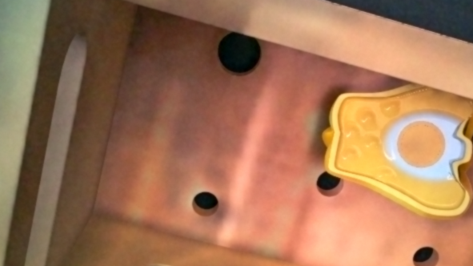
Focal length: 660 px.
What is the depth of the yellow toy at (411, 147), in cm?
24.7
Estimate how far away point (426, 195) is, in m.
0.24
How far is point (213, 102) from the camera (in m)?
0.25
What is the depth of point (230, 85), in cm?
25.2
